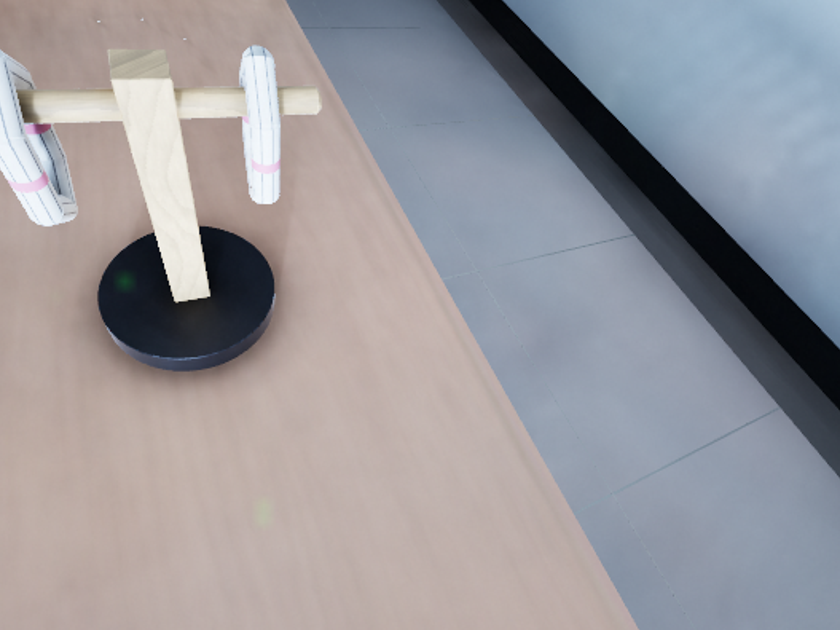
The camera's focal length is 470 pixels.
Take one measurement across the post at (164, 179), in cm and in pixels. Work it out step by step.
Physical size ≈ 9.7 cm
Opposite edges: (112, 49), (235, 358)
Size in pixels = √((235 - 112)² + (358 - 49)²) = 333 px
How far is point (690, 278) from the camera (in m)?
1.422
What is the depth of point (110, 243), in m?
0.191
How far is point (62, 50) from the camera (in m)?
0.251
